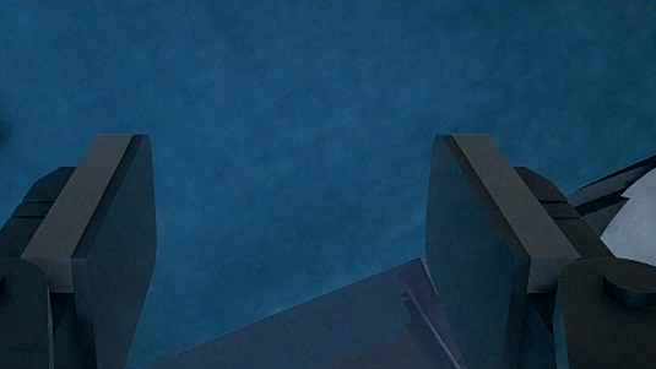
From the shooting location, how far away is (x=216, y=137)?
355mm

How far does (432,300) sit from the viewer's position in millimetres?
579

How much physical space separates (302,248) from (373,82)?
3.70 inches

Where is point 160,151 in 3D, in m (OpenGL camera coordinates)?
(-0.079, 0.016, -0.350)

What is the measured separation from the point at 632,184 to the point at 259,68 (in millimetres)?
227

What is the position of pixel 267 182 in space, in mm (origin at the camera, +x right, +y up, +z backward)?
(-30, 1, -373)

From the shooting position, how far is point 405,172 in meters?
0.39

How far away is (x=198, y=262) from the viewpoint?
0.38 m

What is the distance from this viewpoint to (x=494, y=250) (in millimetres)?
84

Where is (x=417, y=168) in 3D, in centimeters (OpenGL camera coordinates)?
(4.5, 0.9, -39.3)

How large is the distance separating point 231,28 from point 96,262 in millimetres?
268

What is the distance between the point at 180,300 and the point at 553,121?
21.4 centimetres

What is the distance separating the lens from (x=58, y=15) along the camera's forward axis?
0.31 m

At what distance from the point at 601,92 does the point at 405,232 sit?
0.12 meters

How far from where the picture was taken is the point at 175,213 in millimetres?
367

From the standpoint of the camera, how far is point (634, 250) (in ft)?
1.37

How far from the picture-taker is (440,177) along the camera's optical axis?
107 mm
